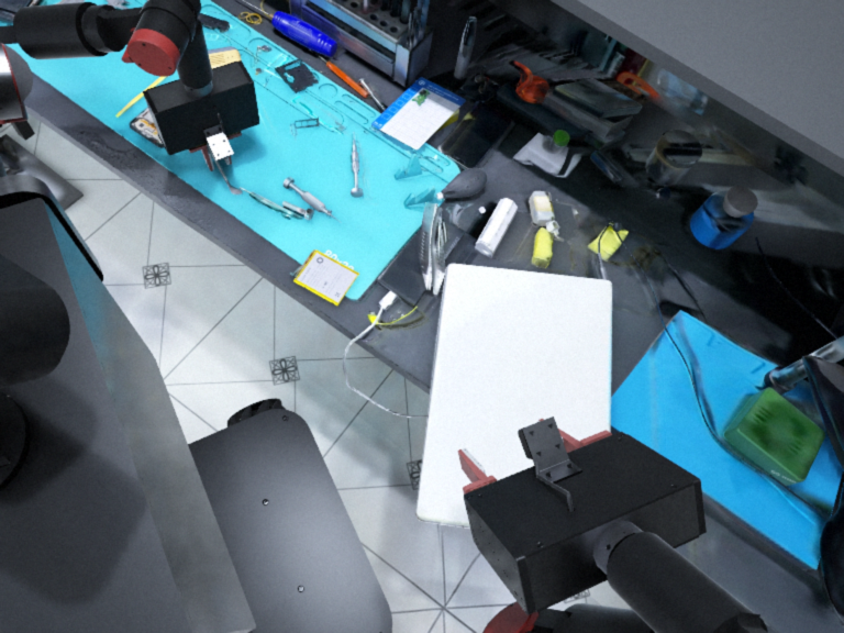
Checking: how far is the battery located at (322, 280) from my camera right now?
0.989 metres
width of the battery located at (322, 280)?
0.079 metres
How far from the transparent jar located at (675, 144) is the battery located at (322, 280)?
0.629 metres
